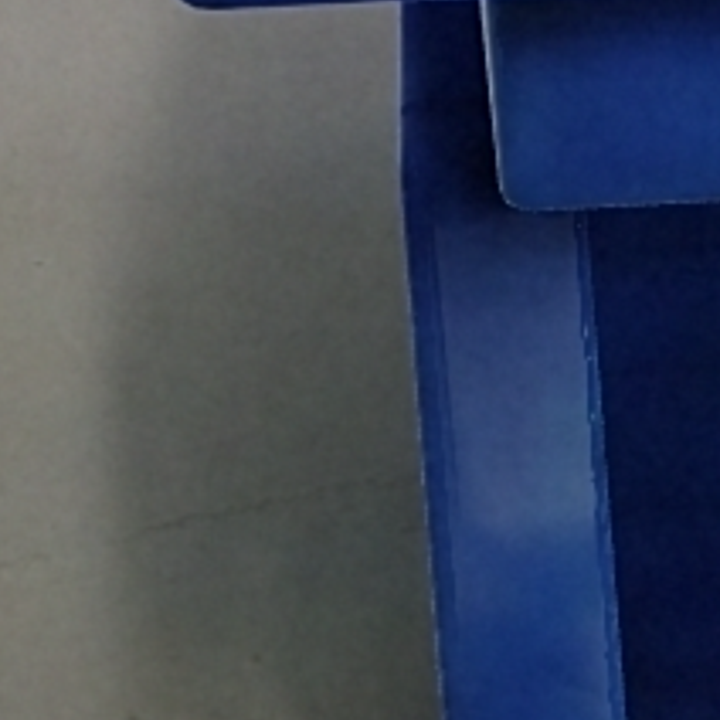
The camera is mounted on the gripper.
The spot at <130, 52> and the spot at <59, 691> differ in depth, and the closer of them is the spot at <59, 691>.
The scene depth at the spot at <205, 426> is 26.3cm.
Comparing the spot at <222, 375> with the spot at <460, 324>, the nearer to the camera is the spot at <460, 324>.
The estimated distance from the spot at <205, 426> to the spot at <663, 697> is 9.3cm.
From the viewpoint of this photo, the spot at <663, 697> is 20.4cm away.
The spot at <185, 660> appears at a camera distance of 22.2cm.
Measured in 3D, the distance from the spot at <59, 691> to the spot at <222, 375> is 7.1cm.
